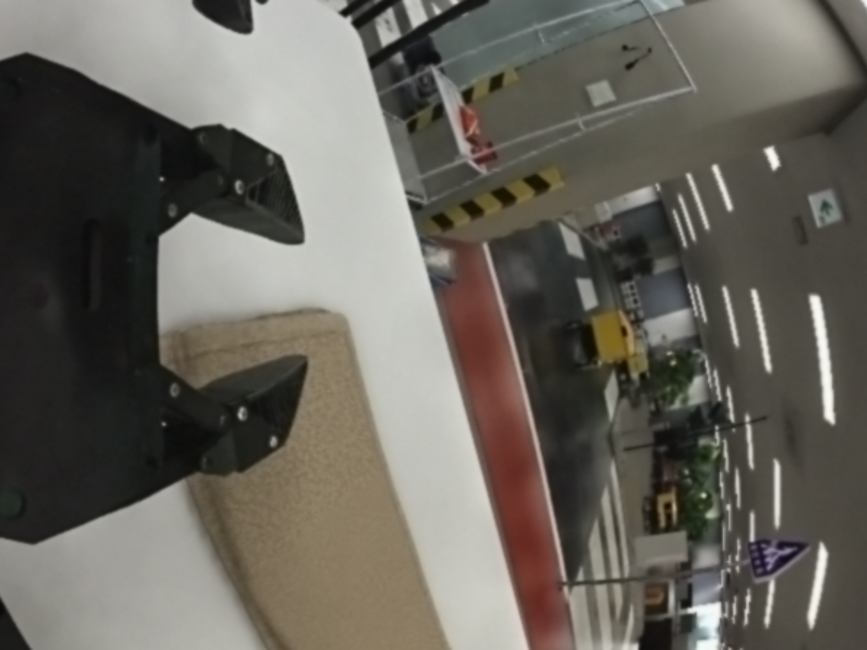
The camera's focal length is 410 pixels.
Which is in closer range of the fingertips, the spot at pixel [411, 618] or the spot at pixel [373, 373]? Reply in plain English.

My pick is the spot at pixel [373, 373].

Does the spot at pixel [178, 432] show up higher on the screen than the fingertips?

No.

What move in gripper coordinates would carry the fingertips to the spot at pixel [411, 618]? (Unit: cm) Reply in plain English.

It's 3.6cm right, 28.5cm down and 9.6cm forward.

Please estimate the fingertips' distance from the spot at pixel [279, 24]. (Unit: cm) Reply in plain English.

It's 37.9cm.

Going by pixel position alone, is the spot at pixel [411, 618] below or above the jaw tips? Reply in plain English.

In the picture, the spot at pixel [411, 618] is below the jaw tips.

